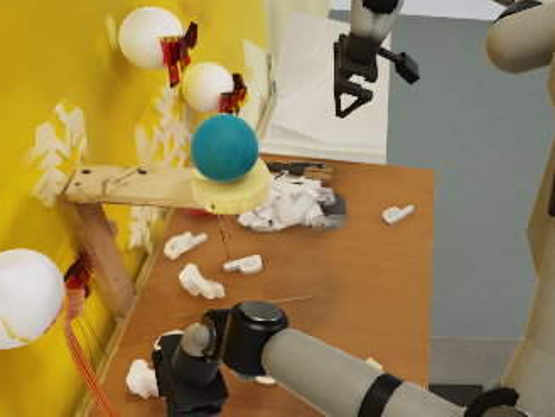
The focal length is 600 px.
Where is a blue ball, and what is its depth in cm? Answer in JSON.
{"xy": [226, 149], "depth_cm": 69.4}
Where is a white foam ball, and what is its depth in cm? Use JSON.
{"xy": [198, 86], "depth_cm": 113.2}
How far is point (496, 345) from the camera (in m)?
1.456
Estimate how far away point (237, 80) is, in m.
1.236
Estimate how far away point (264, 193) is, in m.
0.749
